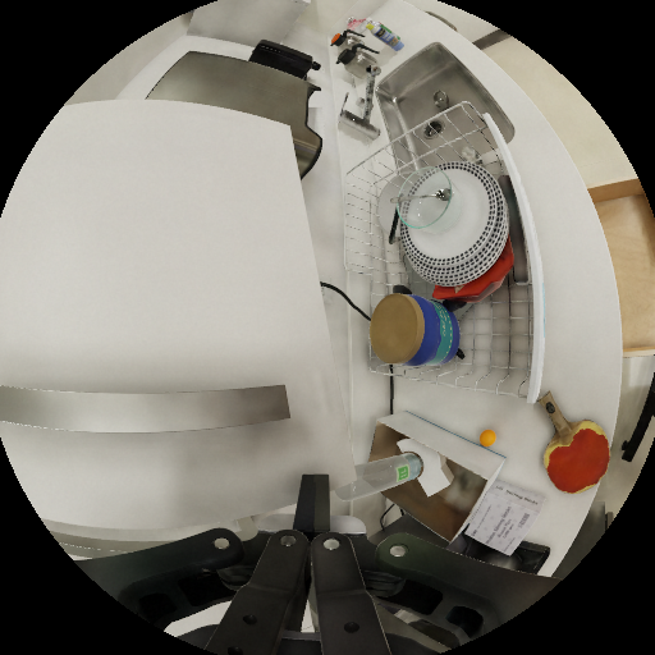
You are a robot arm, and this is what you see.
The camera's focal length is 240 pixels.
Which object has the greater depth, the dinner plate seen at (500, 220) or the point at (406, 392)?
point at (406, 392)
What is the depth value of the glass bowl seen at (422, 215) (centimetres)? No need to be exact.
50
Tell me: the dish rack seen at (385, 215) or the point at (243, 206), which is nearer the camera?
point at (243, 206)
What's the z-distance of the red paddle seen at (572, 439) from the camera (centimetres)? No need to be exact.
24
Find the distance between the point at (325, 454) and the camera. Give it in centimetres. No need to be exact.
11
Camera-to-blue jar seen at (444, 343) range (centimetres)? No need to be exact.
46
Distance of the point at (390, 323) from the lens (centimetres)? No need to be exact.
49
